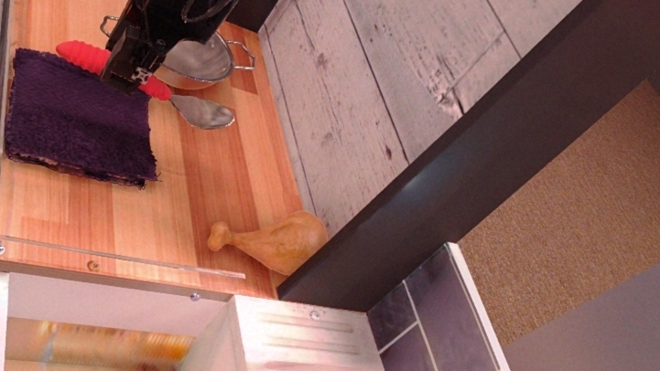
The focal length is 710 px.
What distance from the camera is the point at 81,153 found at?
0.474 meters

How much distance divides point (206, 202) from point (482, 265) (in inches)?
50.54

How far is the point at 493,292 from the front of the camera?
1.665m

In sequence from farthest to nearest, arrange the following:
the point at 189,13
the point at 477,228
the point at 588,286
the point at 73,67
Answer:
1. the point at 588,286
2. the point at 477,228
3. the point at 73,67
4. the point at 189,13

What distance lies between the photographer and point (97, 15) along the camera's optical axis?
60.4cm

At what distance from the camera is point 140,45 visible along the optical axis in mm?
442

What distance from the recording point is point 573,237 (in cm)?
209.1

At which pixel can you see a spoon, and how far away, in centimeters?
(200, 117), 52.1 centimeters

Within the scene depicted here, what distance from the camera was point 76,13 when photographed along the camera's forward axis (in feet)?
1.936

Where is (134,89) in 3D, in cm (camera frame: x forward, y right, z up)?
(47.0, -13.2, 6.5)

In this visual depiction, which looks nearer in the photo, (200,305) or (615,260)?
(200,305)

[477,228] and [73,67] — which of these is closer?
[73,67]

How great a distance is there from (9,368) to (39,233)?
0.108m

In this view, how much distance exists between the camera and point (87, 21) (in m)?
0.591

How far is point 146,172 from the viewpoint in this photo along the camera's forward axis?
0.503 m

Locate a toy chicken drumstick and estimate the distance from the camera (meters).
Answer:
(273, 249), 0.503 meters

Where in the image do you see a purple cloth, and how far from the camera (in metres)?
(100,120), 0.513 metres

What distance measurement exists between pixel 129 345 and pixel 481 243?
4.528 ft

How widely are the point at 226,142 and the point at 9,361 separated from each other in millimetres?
240

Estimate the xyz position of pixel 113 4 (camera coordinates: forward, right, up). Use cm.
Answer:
(62.8, -19.4, 16.2)
